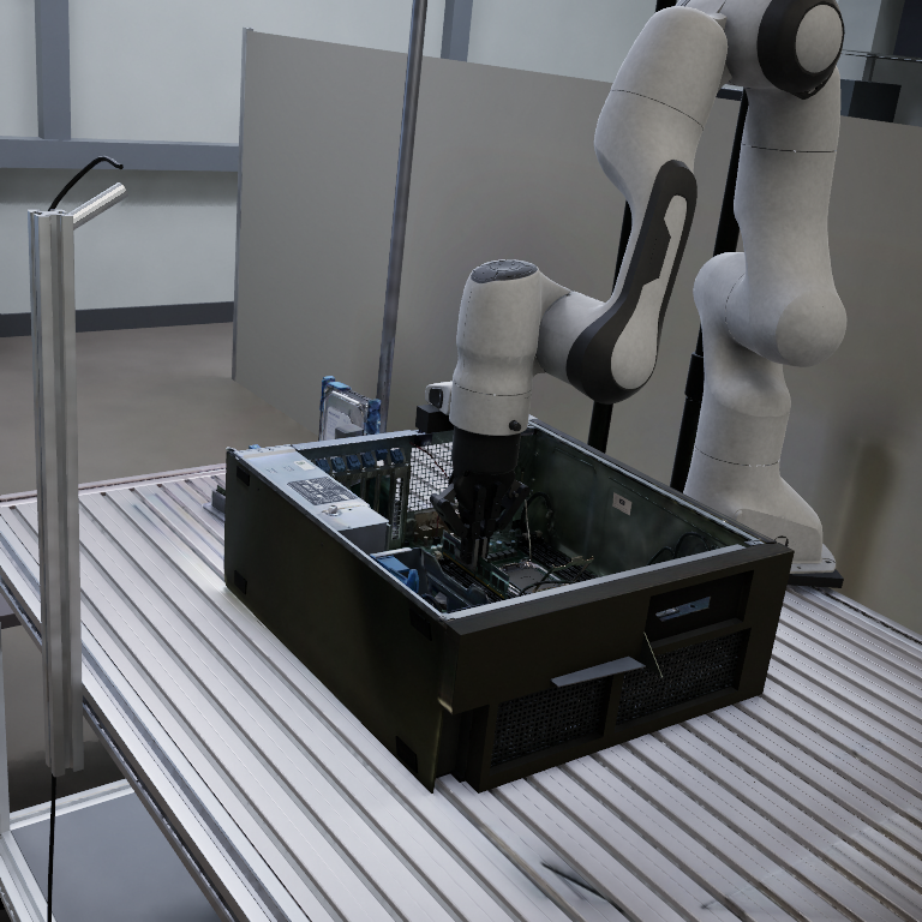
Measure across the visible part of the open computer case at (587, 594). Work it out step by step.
Real span ≈ 54.6 cm
Edge pixels: (268, 629), (789, 573)
Span in the image = √((789 − 268)² + (629 − 573)²) = 524 px
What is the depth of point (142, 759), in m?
1.022
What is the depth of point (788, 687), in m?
1.259
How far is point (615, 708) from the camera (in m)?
1.090
